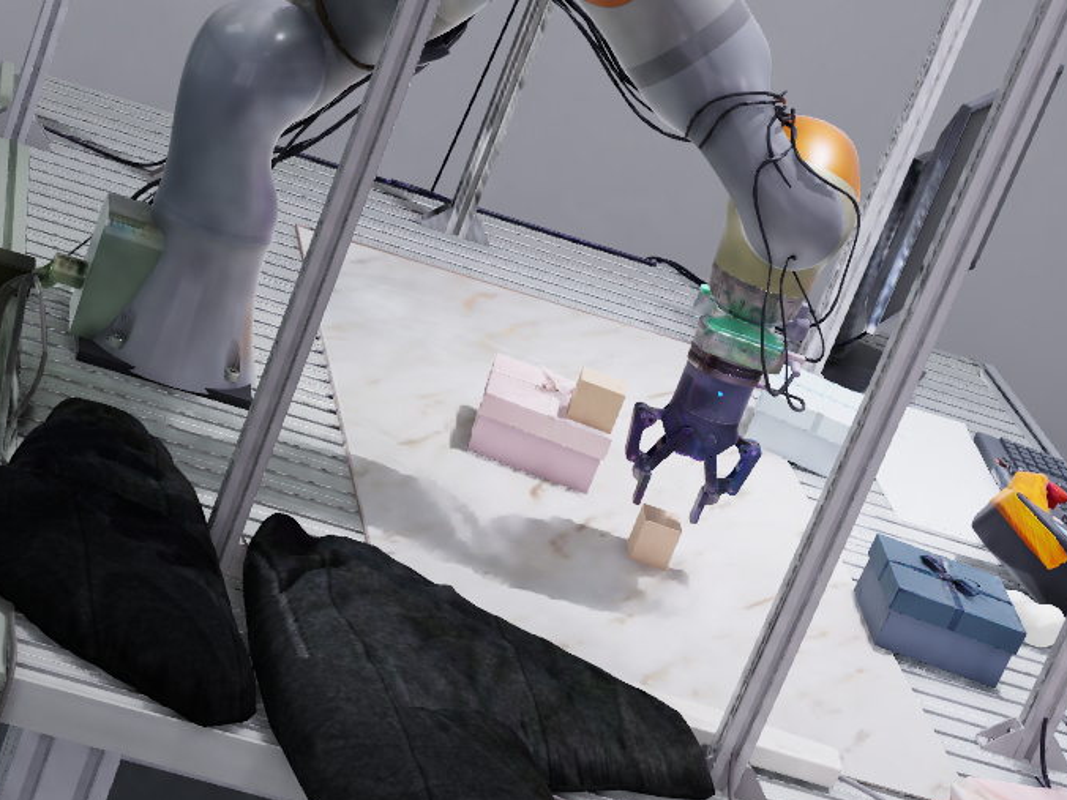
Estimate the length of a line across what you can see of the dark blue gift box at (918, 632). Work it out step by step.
Actual size ≈ 19.3 cm
Endpoints: (854, 590), (997, 684)
Apparent size = √((997 − 854)² + (684 − 590)²) = 171 px
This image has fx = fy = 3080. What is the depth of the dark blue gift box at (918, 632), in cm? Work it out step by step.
Depth = focal length × actual size / apparent size = 3080 × 19.3 / 171 = 347.6 cm
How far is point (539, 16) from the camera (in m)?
4.051
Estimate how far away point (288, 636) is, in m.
2.680
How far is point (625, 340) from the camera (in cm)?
397.3
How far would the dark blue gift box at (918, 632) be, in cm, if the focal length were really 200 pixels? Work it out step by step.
Depth = focal length × actual size / apparent size = 200 × 19.3 / 171 = 22.6 cm
